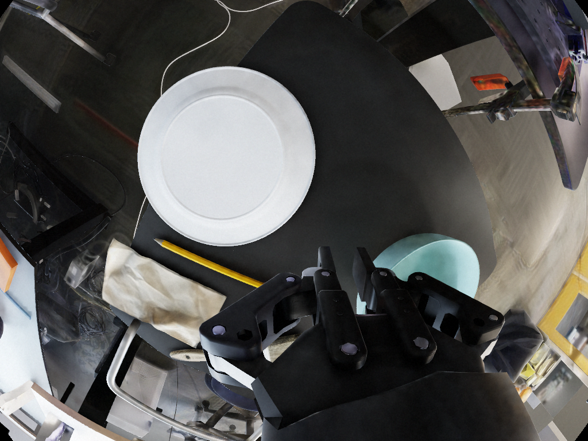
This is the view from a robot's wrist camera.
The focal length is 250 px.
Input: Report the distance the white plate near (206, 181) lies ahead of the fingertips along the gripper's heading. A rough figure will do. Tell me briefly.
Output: Roughly 0.08 m ahead of the tips.
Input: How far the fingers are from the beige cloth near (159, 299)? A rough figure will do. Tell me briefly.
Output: The beige cloth near (159, 299) is 0.25 m away.
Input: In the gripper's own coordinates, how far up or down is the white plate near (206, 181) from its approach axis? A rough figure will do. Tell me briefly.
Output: The gripper should go 0.05 m up.
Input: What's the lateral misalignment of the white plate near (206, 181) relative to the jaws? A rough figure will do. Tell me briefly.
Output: Maybe 0.12 m left.
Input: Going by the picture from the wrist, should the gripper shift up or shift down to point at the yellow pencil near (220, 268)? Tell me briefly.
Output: In the picture, down.
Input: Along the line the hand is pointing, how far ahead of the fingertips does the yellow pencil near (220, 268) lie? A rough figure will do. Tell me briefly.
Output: It's 0.08 m.
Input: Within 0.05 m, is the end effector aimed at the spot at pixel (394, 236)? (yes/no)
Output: No.
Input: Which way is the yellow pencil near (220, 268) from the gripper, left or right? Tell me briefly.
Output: Left!
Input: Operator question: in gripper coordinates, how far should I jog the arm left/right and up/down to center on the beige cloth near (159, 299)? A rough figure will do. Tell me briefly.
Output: The gripper should go 0.21 m left and 0.10 m down.
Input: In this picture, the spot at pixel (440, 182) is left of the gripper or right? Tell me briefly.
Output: The spot at pixel (440, 182)? right.
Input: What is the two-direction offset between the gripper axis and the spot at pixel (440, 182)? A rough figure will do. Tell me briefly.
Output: Shift 0.15 m right and 0.04 m up.
